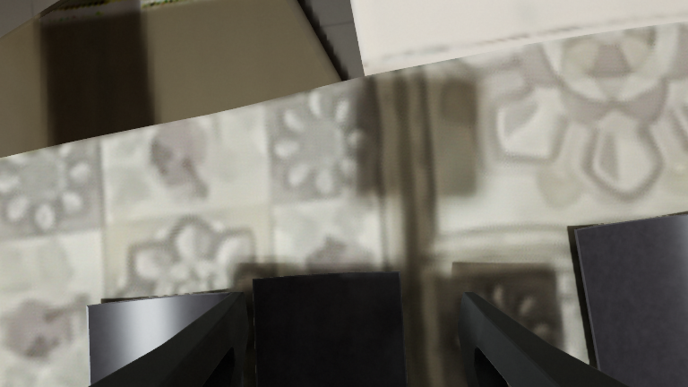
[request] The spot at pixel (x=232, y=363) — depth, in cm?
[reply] ~10.3 centimetres
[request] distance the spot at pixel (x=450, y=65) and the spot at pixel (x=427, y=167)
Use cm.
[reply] ~3.7 centimetres
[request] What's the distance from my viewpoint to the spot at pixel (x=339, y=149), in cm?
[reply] ~14.5 centimetres
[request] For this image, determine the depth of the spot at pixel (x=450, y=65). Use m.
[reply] ~0.146 metres
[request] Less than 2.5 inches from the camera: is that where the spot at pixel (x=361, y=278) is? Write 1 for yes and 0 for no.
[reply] 0
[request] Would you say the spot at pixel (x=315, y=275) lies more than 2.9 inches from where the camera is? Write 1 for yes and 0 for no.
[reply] 1
